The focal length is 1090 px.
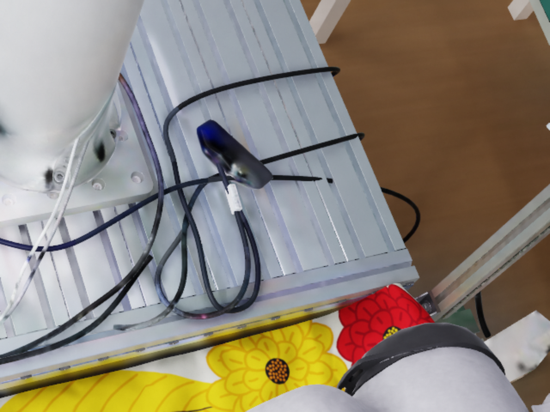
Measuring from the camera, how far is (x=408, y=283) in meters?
1.243

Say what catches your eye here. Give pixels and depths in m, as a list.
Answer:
- looped cable [204, 316]: 1.125 m
- thin cable [152, 198]: 1.156 m

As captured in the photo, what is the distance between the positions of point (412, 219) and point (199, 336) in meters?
1.218

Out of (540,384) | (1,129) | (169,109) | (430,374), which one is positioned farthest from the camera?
(540,384)

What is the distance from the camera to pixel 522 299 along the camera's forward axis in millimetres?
2294

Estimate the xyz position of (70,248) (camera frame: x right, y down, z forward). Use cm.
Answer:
(-21.2, 4.4, 113.5)

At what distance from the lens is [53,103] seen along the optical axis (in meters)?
1.016

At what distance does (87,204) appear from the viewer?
1.137m

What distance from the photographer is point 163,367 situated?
3.821ft

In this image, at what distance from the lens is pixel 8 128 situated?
3.513 ft

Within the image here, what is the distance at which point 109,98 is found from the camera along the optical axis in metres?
1.074

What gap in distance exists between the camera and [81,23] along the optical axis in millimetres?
914

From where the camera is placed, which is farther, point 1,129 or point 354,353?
point 354,353

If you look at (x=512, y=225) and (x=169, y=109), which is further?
(x=169, y=109)

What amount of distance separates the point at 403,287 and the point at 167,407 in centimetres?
30.5

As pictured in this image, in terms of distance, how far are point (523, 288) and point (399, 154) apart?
15.39 inches

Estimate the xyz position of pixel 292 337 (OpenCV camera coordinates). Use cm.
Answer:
(2.0, 14.8, 122.3)

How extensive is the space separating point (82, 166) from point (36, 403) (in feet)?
0.803
